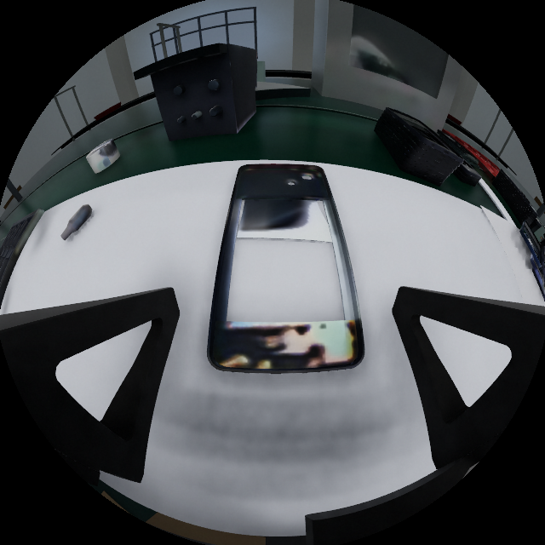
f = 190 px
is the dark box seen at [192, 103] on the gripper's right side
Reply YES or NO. NO
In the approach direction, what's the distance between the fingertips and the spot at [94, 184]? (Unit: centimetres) Roughly 17.5 centimetres ahead of the tips.
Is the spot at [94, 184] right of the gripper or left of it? Left, as far as I can tell.
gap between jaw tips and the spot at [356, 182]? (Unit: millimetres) The fingertips are 144 millimetres from the spot at [356, 182].
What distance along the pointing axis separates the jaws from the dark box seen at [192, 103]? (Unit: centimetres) Roughly 19.5 centimetres.
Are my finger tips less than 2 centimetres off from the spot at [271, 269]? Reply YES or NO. NO
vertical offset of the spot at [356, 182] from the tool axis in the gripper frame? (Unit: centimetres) The up/down offset of the spot at [356, 182] from the tool axis, in gripper coordinates, is 5.6 centimetres up.
